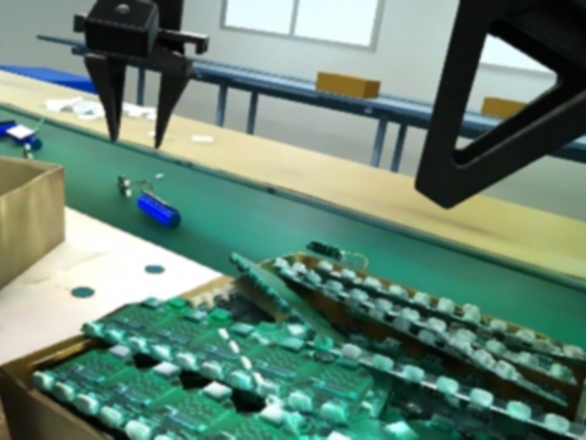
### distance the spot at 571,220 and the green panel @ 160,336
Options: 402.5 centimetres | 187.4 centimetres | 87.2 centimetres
87.2 centimetres

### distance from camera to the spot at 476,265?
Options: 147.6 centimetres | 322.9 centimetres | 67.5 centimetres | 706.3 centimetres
67.5 centimetres

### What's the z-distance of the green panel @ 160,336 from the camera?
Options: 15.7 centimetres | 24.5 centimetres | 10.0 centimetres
24.5 centimetres

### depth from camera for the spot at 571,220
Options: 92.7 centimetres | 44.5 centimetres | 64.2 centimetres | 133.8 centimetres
92.7 centimetres

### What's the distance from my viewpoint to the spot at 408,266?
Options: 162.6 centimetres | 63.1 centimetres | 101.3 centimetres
63.1 centimetres

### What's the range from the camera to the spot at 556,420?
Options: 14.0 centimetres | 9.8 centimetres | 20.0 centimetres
20.0 centimetres

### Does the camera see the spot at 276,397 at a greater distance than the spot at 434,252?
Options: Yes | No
No

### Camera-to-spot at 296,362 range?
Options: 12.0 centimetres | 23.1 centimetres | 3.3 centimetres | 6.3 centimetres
23.1 centimetres

